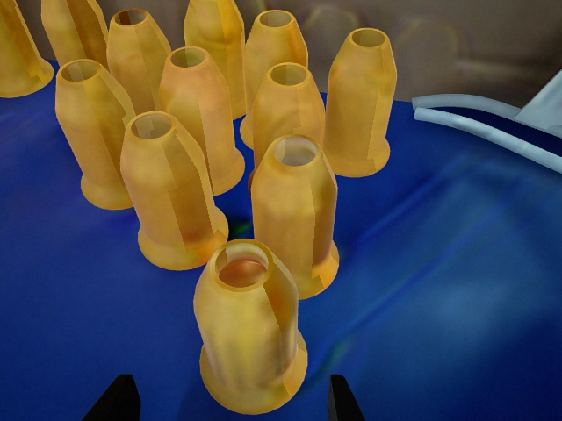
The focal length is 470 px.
Need depth of the yellow hollow tapered cylinder seen at (353, 103) from the camera. [meters] Round it. 0.18 m
Distance of the white cables seen at (487, 103) from the lens (meters)? Round it. 0.21 m
Give the depth of point (84, 174) relative to the camera. [meters] Round it. 0.19 m
